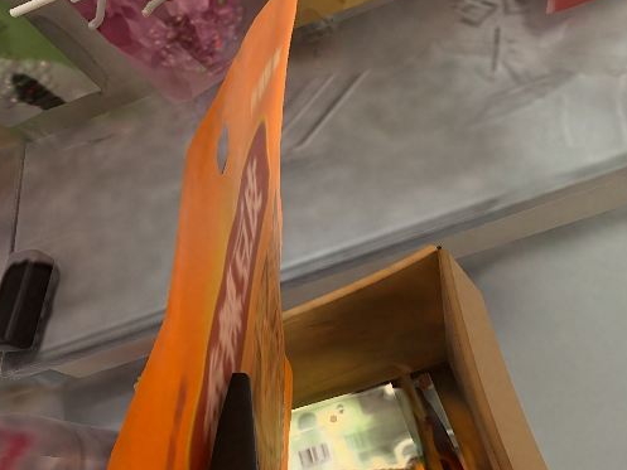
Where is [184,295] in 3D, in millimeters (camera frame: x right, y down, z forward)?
(-18, 9, 70)

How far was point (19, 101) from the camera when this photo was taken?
20.21 inches

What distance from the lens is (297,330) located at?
35.3 centimetres

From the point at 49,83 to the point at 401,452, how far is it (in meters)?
0.512

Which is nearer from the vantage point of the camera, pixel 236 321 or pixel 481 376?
pixel 236 321

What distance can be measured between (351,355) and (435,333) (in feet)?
0.276

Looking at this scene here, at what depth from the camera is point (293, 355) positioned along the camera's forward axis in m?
0.395

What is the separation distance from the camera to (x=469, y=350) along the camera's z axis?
0.288m

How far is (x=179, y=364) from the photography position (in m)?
0.068

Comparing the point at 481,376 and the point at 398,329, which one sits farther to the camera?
the point at 398,329

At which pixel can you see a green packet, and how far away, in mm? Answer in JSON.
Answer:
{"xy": [10, 88], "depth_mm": 497}

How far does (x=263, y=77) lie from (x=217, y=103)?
55 millimetres

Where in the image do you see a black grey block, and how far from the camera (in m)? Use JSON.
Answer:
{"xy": [24, 313], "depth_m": 0.535}

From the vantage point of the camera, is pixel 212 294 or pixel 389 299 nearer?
pixel 212 294

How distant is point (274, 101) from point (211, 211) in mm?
81

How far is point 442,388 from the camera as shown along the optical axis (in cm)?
53.3

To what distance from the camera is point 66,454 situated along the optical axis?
40.9 centimetres

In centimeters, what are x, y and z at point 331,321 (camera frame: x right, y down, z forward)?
(1.3, 6.3, 35.9)

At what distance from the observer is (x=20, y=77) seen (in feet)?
1.598
